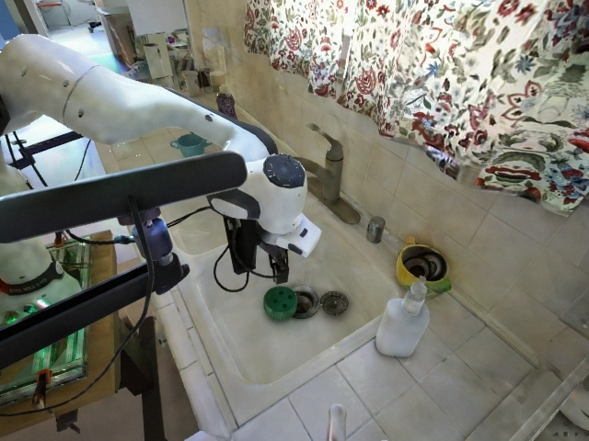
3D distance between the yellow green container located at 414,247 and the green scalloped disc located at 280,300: 40.3 cm
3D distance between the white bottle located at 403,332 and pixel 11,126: 73.4 cm
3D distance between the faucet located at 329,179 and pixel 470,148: 45.8 cm
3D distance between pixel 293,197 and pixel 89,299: 31.0 cm
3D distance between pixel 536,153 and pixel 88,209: 56.2 cm
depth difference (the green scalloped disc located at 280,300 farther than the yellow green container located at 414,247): 14.0 cm
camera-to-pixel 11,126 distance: 49.3 cm
